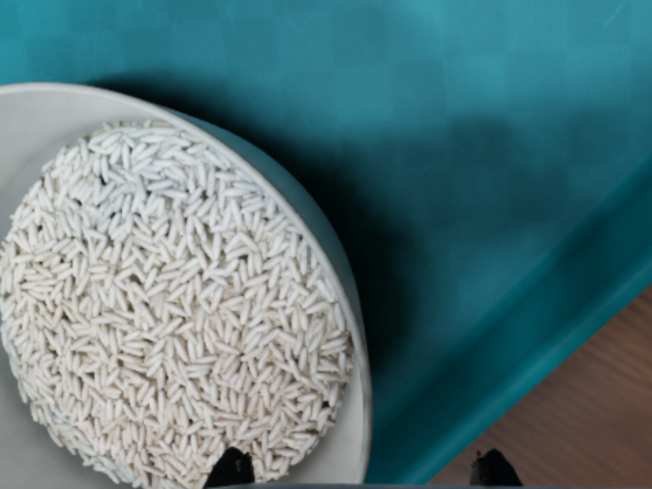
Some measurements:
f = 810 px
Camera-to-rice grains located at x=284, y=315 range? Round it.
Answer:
Roughly 7 inches
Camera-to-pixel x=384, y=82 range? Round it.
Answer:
Roughly 7 inches
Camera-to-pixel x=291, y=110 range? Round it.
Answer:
Roughly 7 inches
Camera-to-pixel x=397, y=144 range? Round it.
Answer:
Roughly 7 inches
